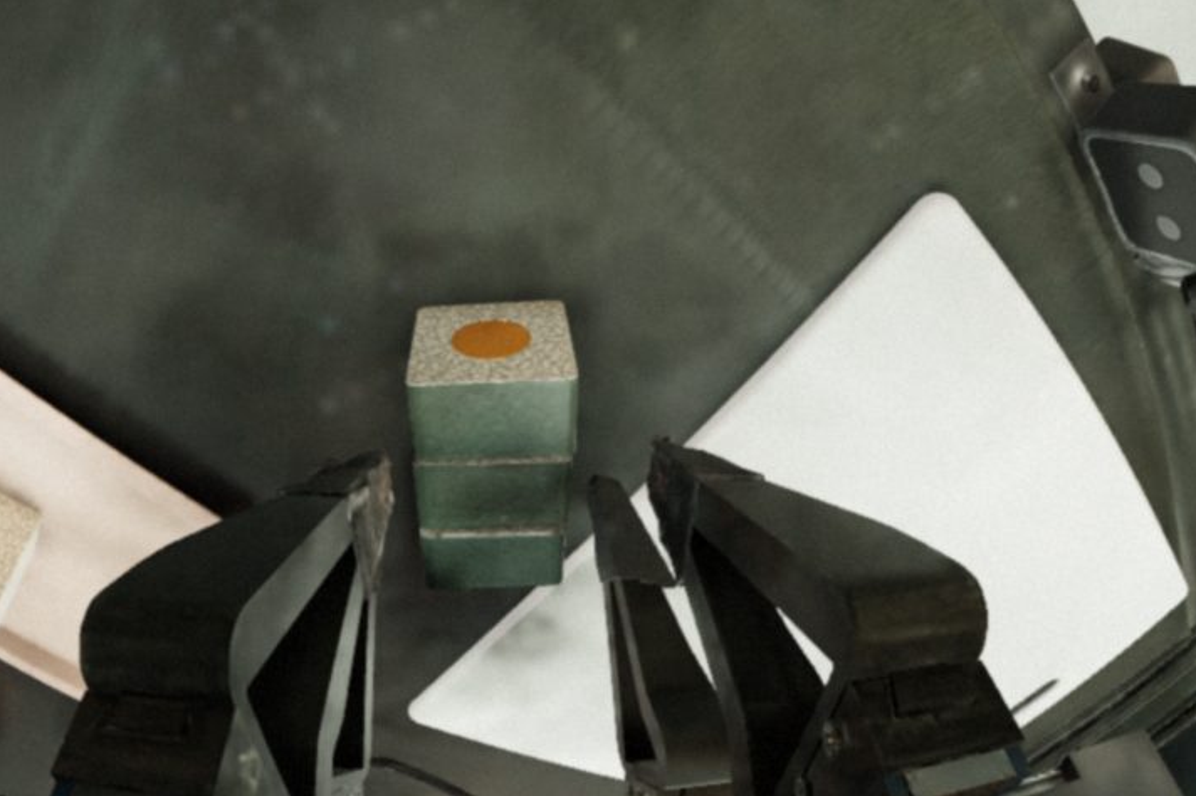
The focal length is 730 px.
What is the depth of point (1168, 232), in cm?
14.0
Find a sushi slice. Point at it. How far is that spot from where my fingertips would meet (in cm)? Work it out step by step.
Where the fingertips would meet: pixel (518, 454), depth ≈ 14.8 cm
Sushi slice: pixel (487, 481), depth ≈ 16.8 cm
Ahead = object depth - fingertip depth = 16.8 - 14.8 = 2.0 cm
Right of the fingertips ≈ -0.7 cm
Down from the fingertips ≈ 0.6 cm
Distance = √(ahead² + right² + down²) = √(2.0² + (-0.7)² + 0.6²) = 2.2 cm
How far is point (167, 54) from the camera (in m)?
0.134
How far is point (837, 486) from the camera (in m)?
0.223
